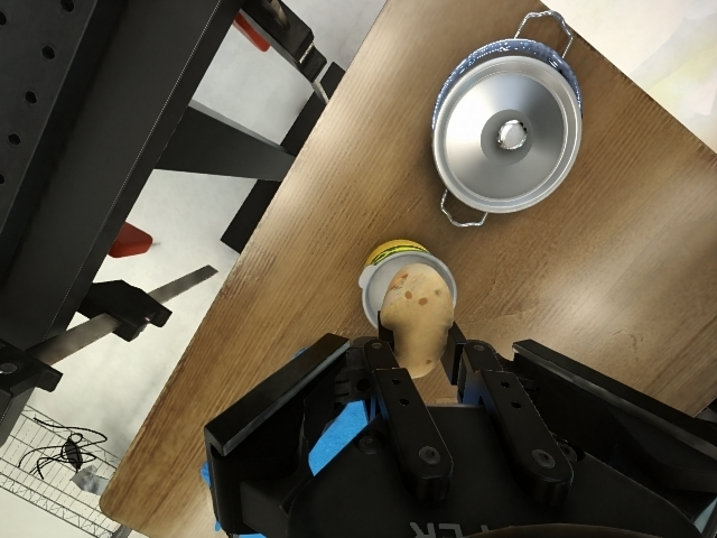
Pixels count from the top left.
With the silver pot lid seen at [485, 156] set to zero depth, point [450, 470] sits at -13.8 centimetres.
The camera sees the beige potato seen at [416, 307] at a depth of 13.5 centimetres.
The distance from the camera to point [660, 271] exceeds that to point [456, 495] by 19.1 centimetres.
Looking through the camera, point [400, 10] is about 21.1 centimetres away.
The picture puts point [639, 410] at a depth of 8.5 centimetres.
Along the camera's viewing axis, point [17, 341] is 20.7 centimetres out.
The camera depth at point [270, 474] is 7.1 centimetres.
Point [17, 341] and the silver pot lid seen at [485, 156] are 34.6 centimetres apart.
